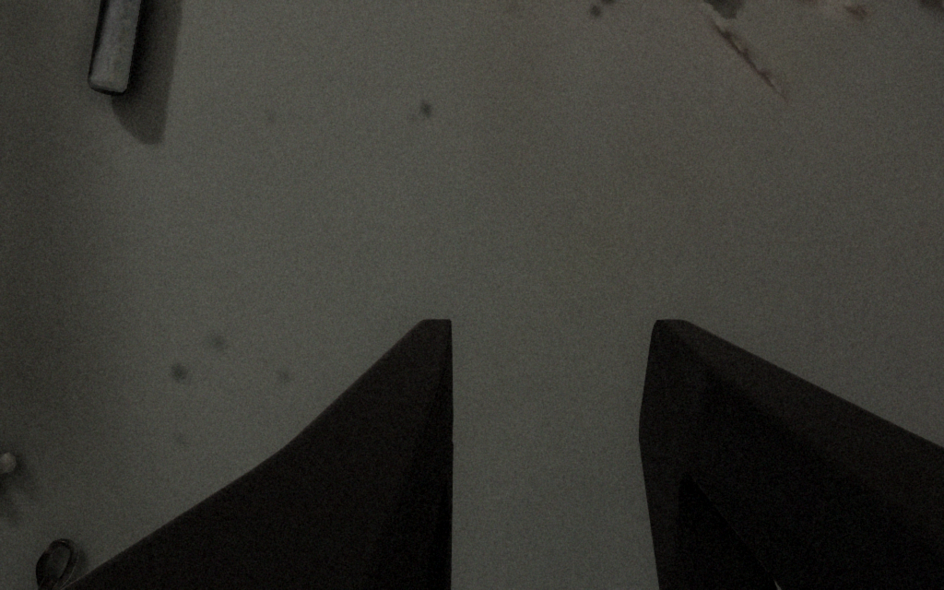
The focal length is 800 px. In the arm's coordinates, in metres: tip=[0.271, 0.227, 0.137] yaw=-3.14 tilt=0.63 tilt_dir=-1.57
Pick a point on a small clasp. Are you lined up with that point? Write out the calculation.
Small clasp: pixel (45, 580)
Going straight down, the gripper lands at: (512, 366)
Error right in the picture ≈ -0.082 m
Error up in the picture ≈ -0.038 m
Picture right, in the arm's axes = (cos(yaw), sin(yaw)) = (cos(-3.14), sin(-3.14)) = (-1.000, -0.002)
Picture up, in the arm's axes = (-sin(yaw), cos(yaw)) = (0.002, -1.000)
Move = error right × picture right + error up × picture up = -0.082 × (-1.000, -0.002) + (-0.038) × (0.002, -1.000) = (0.082, 0.038) m
New position = tip + move = (0.271, 0.227) + (0.082, 0.038) = (0.353, 0.265) m
Distance to move = √(0.082² + 0.038²) = 0.090 m
Lined up (within 0.02 m)? 0.090 ≥ 0.02, so no
